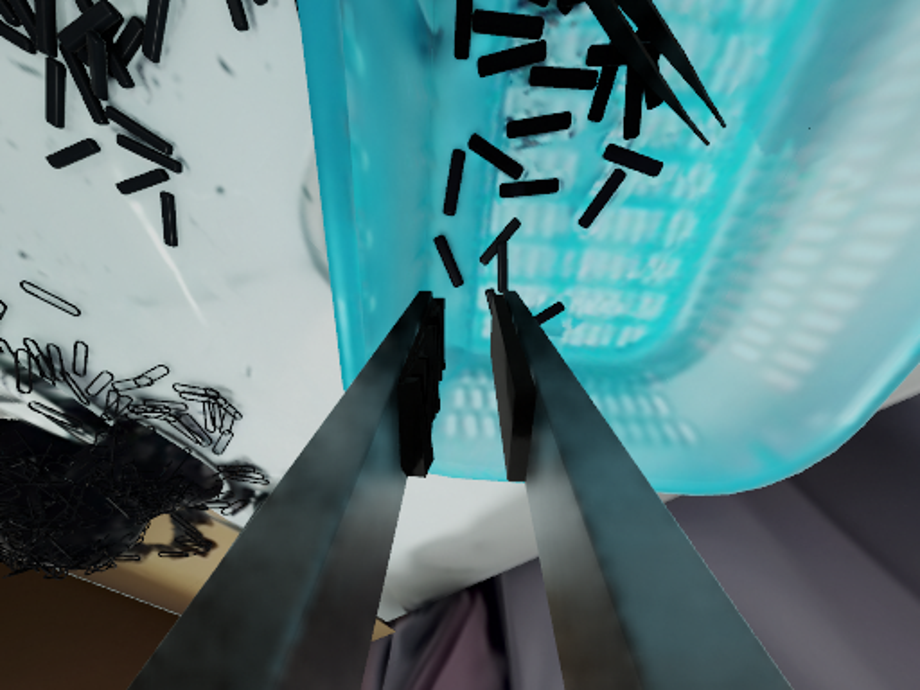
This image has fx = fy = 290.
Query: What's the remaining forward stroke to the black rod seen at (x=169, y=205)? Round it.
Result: 7 centimetres
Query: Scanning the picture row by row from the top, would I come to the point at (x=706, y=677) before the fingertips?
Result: no
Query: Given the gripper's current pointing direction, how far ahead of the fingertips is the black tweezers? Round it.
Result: 5 centimetres
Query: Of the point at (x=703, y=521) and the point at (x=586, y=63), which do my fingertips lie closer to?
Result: the point at (x=586, y=63)
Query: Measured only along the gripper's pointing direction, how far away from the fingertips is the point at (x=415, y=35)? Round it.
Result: 5 centimetres
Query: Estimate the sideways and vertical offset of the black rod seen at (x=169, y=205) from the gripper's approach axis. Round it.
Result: left: 14 centimetres and up: 3 centimetres
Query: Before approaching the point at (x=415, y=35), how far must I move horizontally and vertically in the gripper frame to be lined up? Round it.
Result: left: 2 centimetres and up: 8 centimetres
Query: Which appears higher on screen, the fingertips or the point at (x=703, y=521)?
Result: the fingertips
